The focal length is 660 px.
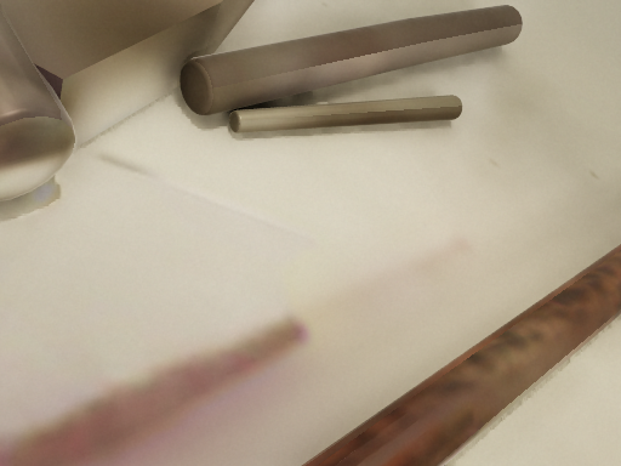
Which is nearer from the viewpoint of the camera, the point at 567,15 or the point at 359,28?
the point at 359,28

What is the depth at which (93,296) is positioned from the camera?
16.5 cm

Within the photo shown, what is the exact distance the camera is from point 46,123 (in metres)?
0.155

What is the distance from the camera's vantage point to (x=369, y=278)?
0.675 feet

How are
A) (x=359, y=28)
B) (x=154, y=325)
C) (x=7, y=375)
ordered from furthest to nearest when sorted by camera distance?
(x=359, y=28), (x=154, y=325), (x=7, y=375)

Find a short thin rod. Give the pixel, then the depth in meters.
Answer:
(346, 109), 0.242 meters

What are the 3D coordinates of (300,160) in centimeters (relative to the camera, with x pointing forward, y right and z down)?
(22.8, -0.4, -2.5)

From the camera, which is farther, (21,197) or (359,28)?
(359,28)

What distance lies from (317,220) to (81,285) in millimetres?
78

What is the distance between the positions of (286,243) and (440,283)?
5.4cm

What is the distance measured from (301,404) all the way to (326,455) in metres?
0.026

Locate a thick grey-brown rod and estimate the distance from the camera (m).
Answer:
(314, 55), 0.239 m

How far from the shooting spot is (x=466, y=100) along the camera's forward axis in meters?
0.300

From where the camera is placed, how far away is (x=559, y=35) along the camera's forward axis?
391mm

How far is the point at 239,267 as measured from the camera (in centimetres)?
18.9

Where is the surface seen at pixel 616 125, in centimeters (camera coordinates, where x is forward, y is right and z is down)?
(34.4, 15.8, -5.6)

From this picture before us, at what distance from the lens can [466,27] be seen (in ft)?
0.991

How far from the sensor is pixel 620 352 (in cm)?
23.0

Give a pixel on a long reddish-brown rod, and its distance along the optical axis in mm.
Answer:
[417,425], 152 mm

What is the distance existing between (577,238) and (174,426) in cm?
18.2
